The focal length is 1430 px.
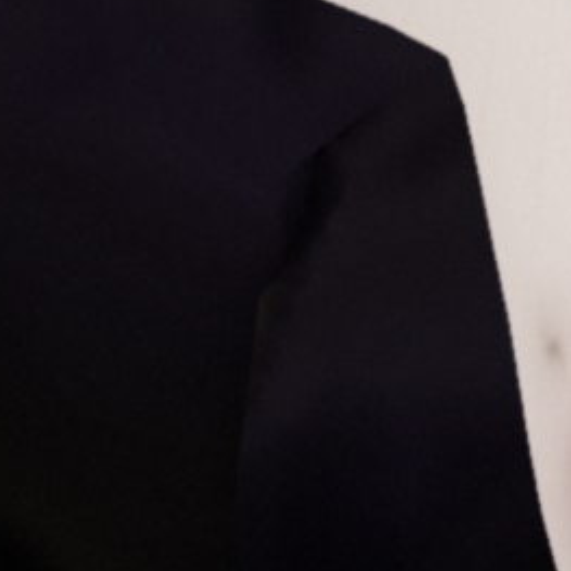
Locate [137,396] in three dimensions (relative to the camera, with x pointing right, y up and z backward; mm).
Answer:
(-17, -13, -172)

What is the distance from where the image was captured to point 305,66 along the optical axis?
132 millimetres

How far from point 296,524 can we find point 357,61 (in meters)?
0.043

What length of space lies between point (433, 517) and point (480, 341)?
0.049 feet

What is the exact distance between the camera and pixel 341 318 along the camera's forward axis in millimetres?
118

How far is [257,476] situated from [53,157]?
4.8 centimetres

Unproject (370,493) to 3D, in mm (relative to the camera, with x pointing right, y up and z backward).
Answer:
(7, -17, -117)

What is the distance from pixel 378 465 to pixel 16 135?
58 mm

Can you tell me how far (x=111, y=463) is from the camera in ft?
0.623

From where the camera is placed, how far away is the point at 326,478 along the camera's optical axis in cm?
11.7

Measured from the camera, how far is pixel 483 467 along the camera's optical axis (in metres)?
0.117

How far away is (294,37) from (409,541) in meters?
0.048

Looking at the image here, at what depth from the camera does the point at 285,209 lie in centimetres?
13.1

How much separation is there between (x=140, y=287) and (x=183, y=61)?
0.028m

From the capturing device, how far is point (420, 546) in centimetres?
11.7

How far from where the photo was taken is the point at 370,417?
0.116 m

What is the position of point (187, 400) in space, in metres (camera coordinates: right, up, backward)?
(-0.011, -0.013, -0.164)

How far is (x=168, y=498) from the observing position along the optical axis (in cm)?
18.5
